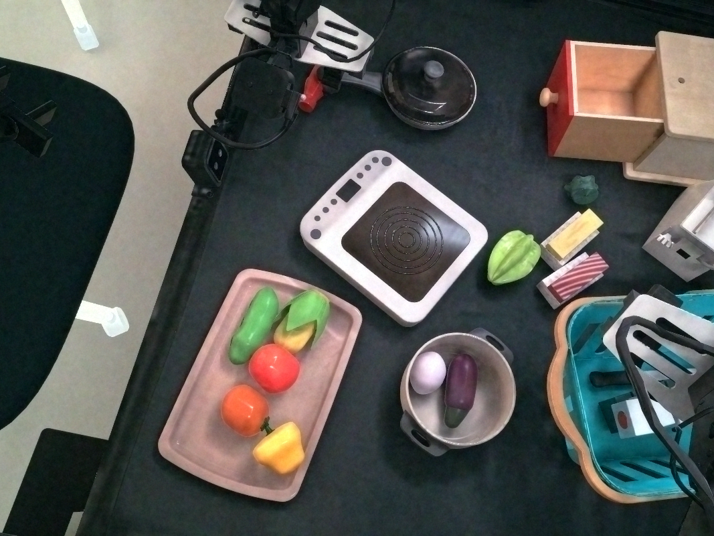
The yellow toy pepper @ (270, 451) is how far from the camera? (in m)
0.572 metres

Camera distance of the pan lid @ (405, 81)? (in m)
0.738 metres

what is distance of the white toy stove @ (357, 227) to the camera
(in m)
0.679 metres

Tell me how far into the scene the wooden drawer box @ (709, 122) sits, measured from the camera. (in m)
0.678 metres

Now find how far the pan lid @ (405, 81) is from the wooden drawer box @ (709, 122). (in m)
0.358 metres

